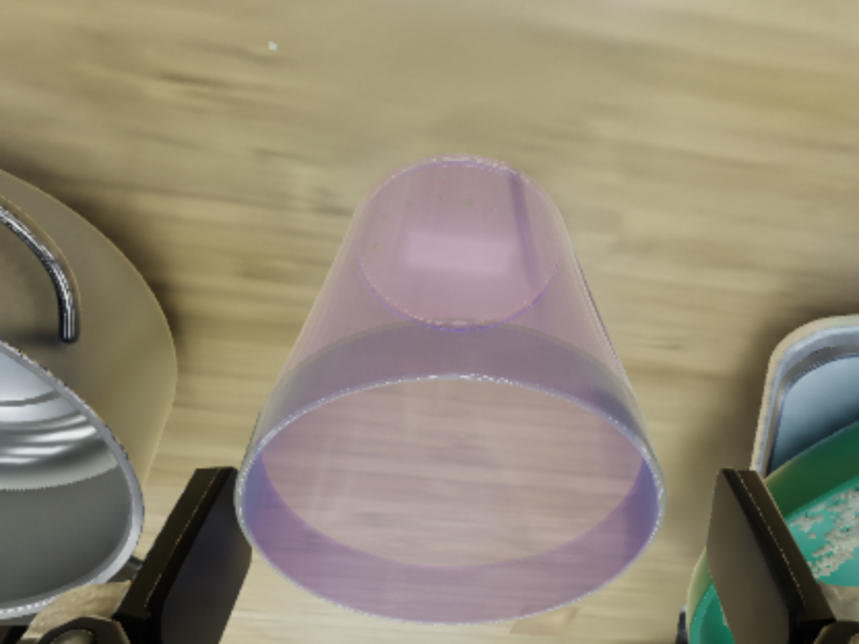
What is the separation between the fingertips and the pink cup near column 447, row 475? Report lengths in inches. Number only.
1.2
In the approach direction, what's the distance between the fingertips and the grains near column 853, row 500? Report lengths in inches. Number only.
2.3
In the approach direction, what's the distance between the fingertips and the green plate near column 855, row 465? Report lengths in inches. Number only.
1.1
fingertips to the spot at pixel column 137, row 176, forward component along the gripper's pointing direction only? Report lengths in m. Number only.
0.052
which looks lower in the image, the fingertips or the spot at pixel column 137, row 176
the fingertips
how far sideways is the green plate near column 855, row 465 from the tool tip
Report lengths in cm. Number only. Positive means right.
9.0
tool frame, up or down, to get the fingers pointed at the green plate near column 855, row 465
down
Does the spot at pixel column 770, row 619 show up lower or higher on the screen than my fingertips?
lower
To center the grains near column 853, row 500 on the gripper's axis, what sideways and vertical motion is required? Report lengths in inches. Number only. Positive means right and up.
(4.3, -2.0)
